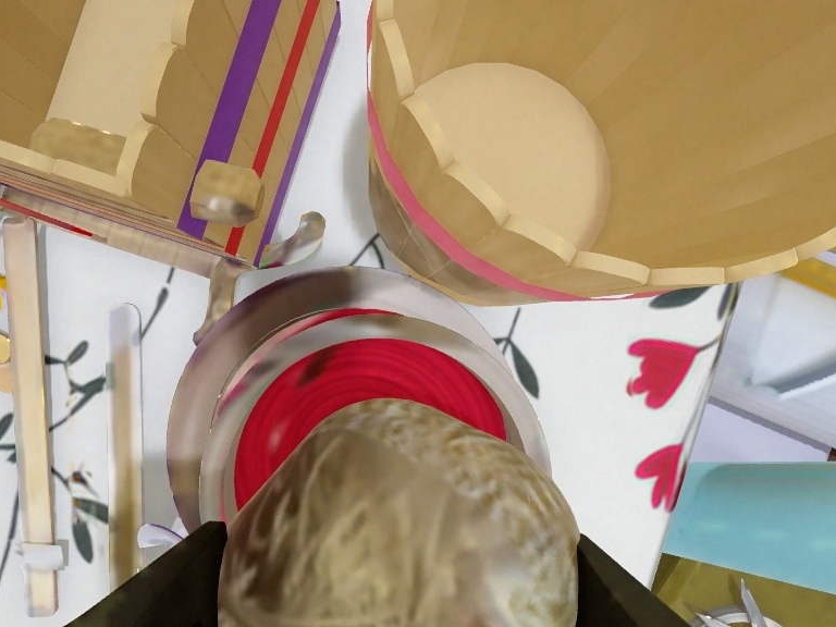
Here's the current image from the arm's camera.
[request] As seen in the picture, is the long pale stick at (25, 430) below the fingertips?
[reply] No.
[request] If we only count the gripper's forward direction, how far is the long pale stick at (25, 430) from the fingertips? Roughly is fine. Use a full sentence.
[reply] Measured along the approach axis, the fingertips are short of the long pale stick at (25, 430) by 0.06 m.
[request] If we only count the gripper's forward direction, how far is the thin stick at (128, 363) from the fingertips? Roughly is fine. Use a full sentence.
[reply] Measured along the approach axis, the fingertips are short of the thin stick at (128, 363) by 0.07 m.
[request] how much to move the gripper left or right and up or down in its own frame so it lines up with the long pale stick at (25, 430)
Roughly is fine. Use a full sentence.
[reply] To center the long pale stick at (25, 430) on the tool axis, the gripper moves 0.10 m to the left and 0.02 m down.
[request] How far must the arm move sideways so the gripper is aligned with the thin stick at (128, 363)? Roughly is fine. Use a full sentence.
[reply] Laterally, the thin stick at (128, 363) lies away from the gripper tips by 0.08 m to the left.
